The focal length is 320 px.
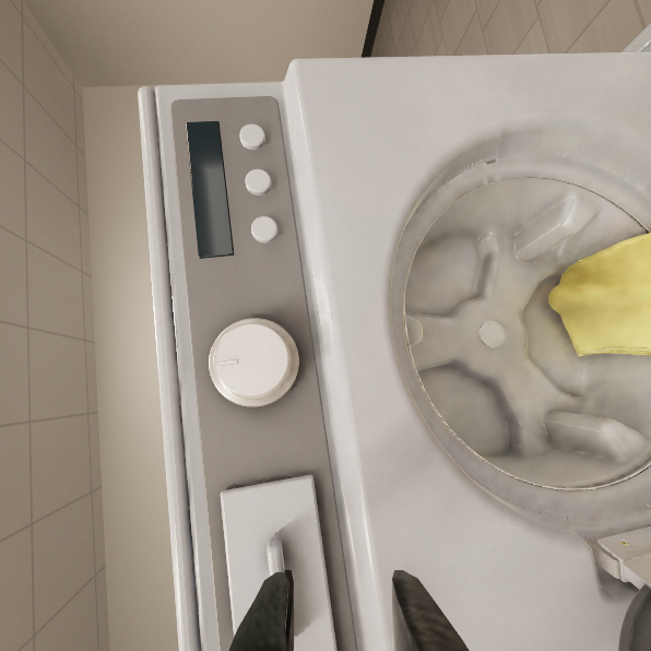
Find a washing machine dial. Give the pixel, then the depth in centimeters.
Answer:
[241,376], 16.5 centimeters

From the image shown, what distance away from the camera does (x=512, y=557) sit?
6.63 inches

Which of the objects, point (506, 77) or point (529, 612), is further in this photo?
point (506, 77)

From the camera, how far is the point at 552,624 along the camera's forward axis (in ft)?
0.54

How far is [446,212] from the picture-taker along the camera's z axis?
0.27m

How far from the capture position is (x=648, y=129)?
0.23m

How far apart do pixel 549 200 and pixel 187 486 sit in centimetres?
34.8

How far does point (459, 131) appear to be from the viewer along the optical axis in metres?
0.21

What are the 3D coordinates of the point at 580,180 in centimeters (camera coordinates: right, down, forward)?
(19.6, -11.2, 25.7)

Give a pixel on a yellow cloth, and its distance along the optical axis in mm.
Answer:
(648, 283), 262 mm

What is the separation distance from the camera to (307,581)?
16.4 centimetres

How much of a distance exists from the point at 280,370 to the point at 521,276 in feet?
0.91

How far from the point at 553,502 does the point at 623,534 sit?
0.04 metres

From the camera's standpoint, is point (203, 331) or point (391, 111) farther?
point (391, 111)

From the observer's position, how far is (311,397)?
0.19 metres

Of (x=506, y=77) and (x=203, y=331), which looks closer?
(x=203, y=331)

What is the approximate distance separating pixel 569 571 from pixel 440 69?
0.31 metres

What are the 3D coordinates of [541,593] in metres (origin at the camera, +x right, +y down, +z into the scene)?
(0.111, 0.140, 0.167)

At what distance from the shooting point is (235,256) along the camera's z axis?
0.20 metres
